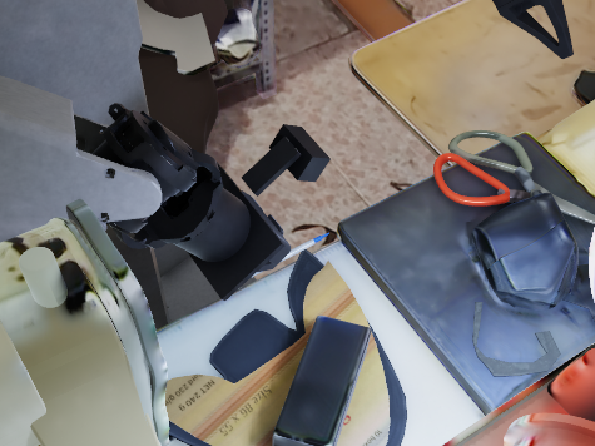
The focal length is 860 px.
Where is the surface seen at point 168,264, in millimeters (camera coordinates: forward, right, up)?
(1470, -218, -71)

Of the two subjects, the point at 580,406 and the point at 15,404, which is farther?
the point at 15,404

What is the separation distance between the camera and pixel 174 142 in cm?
58.1

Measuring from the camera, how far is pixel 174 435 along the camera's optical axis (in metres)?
0.78

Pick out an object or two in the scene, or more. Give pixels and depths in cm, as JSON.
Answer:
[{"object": "dark grey curved strip", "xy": [551, 358], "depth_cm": 80.5}, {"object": "large shears", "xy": [516, 145], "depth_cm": 96.3}, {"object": "black rectangular block", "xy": [335, 351], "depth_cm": 77.6}]

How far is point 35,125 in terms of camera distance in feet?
1.72

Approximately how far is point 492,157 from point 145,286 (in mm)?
502

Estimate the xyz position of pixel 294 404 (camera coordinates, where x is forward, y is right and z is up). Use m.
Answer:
(0.743, -0.002, -0.157)

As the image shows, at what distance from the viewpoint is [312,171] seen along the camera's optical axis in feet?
2.23

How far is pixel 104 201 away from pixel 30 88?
0.10 meters

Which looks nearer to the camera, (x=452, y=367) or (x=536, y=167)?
(x=452, y=367)

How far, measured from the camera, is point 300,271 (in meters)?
0.89

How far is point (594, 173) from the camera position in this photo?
104.0cm

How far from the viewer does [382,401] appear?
79.7 centimetres

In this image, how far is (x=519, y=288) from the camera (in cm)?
82.5

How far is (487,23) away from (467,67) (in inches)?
4.78

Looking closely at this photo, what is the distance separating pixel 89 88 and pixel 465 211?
407 mm
